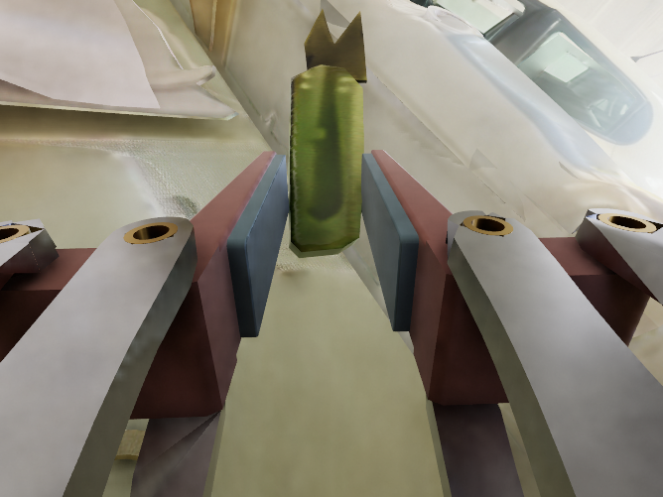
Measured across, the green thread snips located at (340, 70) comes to 2.6cm.
